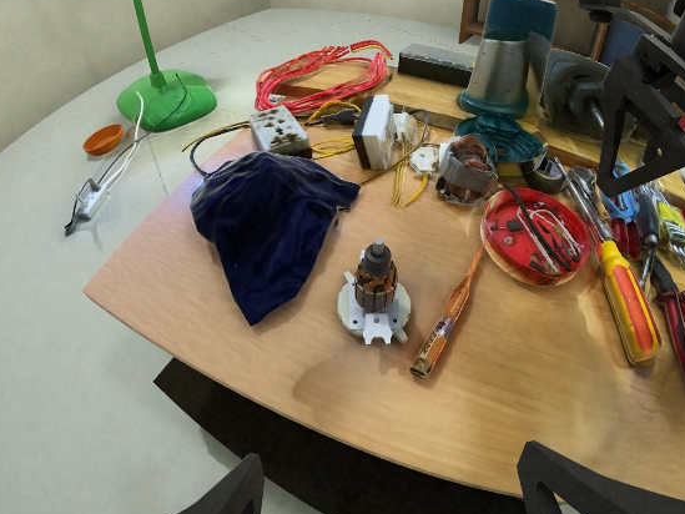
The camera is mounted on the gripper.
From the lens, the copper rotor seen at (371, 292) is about 22.6 centimetres away.
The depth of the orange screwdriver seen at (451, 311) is 24.9 centimetres.
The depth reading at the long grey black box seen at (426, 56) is 48.0 centimetres.
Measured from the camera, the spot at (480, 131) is 40.7 centimetres away.
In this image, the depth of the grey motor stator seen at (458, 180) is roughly 32.5 centimetres.
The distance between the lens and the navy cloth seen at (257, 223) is 27.2 centimetres.
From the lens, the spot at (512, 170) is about 33.8 centimetres away.
